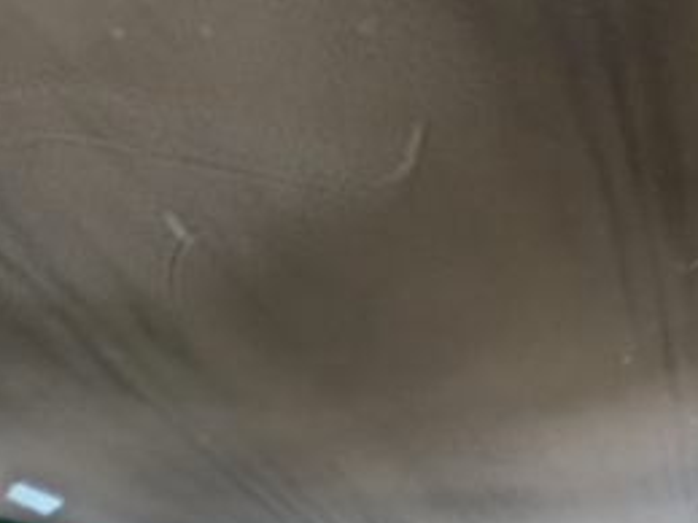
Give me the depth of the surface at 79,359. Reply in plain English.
The photo places the surface at 79,359 at a depth of 17 cm.
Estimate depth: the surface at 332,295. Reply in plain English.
The range from the camera to the surface at 332,295 is 15 cm.
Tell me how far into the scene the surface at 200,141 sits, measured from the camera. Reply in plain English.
From the lens, the surface at 200,141 is about 12 cm away.
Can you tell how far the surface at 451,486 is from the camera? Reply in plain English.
The surface at 451,486 sits 21 cm from the camera.
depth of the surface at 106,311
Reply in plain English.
The camera is separated from the surface at 106,311 by 16 cm.
